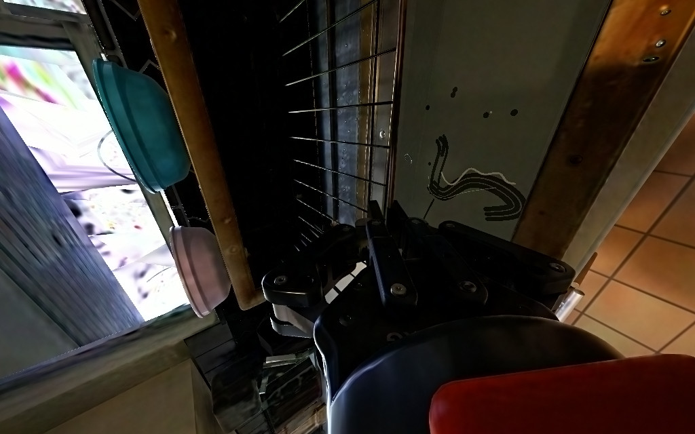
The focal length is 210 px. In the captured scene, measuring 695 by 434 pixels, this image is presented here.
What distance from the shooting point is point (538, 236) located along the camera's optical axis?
153 millimetres

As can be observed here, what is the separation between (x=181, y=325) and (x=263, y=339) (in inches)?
11.01

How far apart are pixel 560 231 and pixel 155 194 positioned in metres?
0.76

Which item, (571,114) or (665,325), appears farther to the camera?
(665,325)

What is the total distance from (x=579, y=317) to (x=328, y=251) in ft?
4.55

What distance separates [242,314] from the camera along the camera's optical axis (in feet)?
2.59

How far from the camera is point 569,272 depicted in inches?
3.40

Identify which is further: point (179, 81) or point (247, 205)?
point (247, 205)

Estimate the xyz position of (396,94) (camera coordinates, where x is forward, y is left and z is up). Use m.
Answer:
(0.126, -0.029, 0.072)

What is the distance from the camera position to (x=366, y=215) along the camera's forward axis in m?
0.31

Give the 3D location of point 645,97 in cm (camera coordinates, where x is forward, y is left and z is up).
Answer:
(10.4, -14.5, 5.8)

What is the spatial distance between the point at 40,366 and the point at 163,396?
0.31 m

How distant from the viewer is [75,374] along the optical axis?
0.59m

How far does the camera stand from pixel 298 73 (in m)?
0.36

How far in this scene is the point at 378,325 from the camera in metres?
0.07

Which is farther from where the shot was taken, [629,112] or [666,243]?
[666,243]

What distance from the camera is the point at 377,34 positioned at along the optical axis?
214 millimetres

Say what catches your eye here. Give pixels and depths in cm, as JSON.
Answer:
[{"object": "teal bowl", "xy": [150, 125], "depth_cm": 17.6}, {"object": "silvery cylinder", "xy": [572, 297], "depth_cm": 32.1}]
